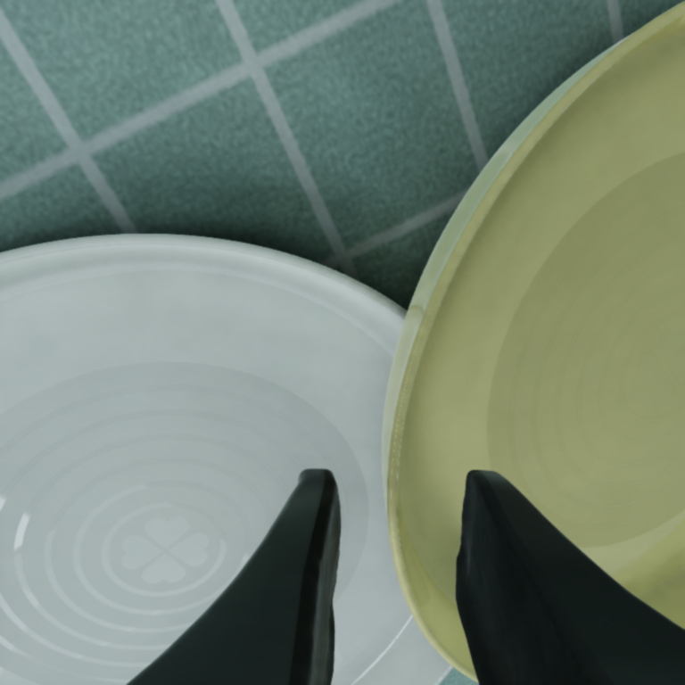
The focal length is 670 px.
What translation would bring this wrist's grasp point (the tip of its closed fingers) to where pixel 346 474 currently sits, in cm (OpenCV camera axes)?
(-0.9, 0.4, 6.2)

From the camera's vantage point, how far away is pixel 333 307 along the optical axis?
15.8 cm

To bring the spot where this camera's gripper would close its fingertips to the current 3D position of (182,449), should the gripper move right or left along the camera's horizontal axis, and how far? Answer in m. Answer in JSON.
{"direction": "left", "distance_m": 0.049}

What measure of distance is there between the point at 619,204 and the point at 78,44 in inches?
4.62

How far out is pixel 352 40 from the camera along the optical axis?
0.453 ft

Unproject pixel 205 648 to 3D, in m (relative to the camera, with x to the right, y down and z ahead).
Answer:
(-0.014, 0.031, 0.068)

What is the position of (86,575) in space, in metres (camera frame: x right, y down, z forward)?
(-0.067, 0.061, 0.175)

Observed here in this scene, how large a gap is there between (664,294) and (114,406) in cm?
13.7

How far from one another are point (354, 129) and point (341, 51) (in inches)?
0.63

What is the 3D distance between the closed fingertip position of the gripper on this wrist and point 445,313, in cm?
4.5

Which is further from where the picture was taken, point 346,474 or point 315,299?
point 346,474

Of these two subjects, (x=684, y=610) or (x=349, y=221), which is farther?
(x=684, y=610)

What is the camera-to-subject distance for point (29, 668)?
7.24 inches

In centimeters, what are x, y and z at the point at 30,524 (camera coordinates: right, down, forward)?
(-7.7, 4.5, 16.4)

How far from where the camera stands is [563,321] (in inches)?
6.13

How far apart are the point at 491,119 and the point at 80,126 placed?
8.8 centimetres

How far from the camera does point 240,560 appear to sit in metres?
0.185

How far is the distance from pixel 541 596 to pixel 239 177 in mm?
103

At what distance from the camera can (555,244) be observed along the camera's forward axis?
0.147 m

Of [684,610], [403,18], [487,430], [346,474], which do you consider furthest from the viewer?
[684,610]

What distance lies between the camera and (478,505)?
0.103 metres

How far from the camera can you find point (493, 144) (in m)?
0.155

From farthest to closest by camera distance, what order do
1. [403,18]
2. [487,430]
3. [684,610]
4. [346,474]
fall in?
[684,610]
[346,474]
[487,430]
[403,18]

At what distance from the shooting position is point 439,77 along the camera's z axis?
0.144 m

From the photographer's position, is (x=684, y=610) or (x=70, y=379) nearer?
(x=70, y=379)

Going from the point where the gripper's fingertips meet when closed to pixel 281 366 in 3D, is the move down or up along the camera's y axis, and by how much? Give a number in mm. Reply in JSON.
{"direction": "up", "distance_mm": 26}

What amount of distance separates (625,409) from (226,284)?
10.9cm
